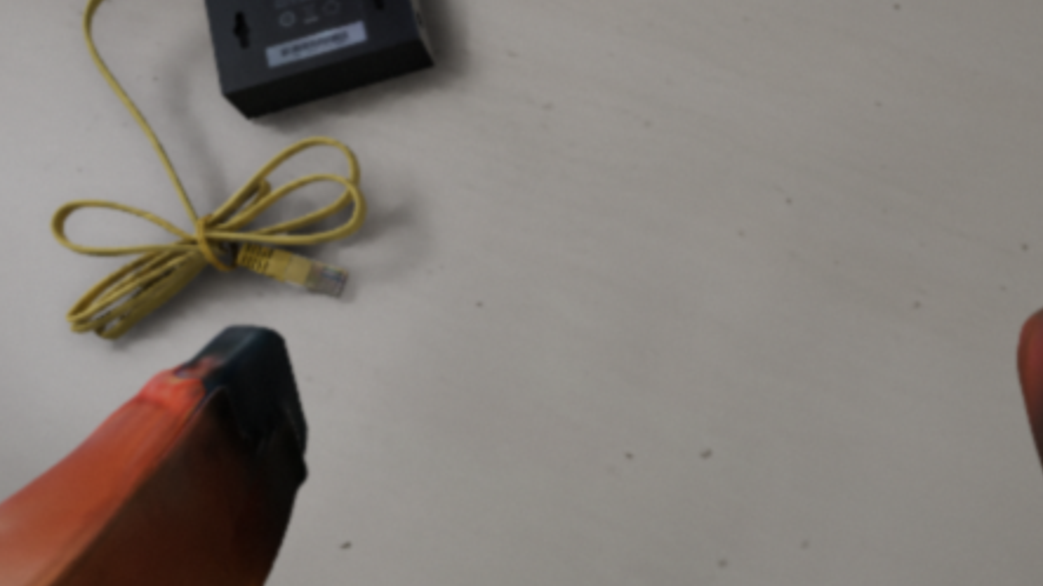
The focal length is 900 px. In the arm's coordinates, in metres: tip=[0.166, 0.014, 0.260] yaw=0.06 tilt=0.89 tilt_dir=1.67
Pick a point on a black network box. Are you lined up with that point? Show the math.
Black network box: pixel (361, 3)
Spot straight below the gripper: (680, 475)
Offset right in the picture ≈ -0.127 m
Offset up in the picture ≈ 0.188 m
Picture right, in the arm's axes = (cos(yaw), sin(yaw)) = (cos(0.06), sin(0.06)) = (0.998, 0.060)
Picture up, in the arm's axes = (-sin(yaw), cos(yaw)) = (-0.060, 0.998)
Move = offset right * picture right + offset up * picture up = -0.127 * (0.998, 0.060) + 0.188 * (-0.060, 0.998) = (-0.138, 0.180) m
Target = tip + move = (0.166, 0.014) + (-0.138, 0.180) = (0.028, 0.194) m
Length of the move = sqrt((-0.138)^2 + 0.180^2) = 0.227 m
Lined up (within 0.02 m)? 0.227 >= 0.02, so no
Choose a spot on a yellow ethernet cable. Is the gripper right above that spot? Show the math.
Yellow ethernet cable: pixel (208, 238)
Spot straight below the gripper: (680, 475)
Offset right in the picture ≈ -0.179 m
Offset up in the picture ≈ 0.088 m
Picture right, in the arm's axes = (cos(yaw), sin(yaw)) = (cos(0.06), sin(0.06)) = (0.998, 0.060)
Picture up, in the arm's axes = (-sin(yaw), cos(yaw)) = (-0.060, 0.998)
Move = offset right * picture right + offset up * picture up = -0.179 * (0.998, 0.060) + 0.088 * (-0.060, 0.998) = (-0.184, 0.077) m
Target = tip + move = (0.166, 0.014) + (-0.184, 0.077) = (-0.018, 0.091) m
Length of the move = sqrt((-0.184)^2 + 0.077^2) = 0.199 m
Lined up (within 0.02 m)? 0.199 >= 0.02, so no
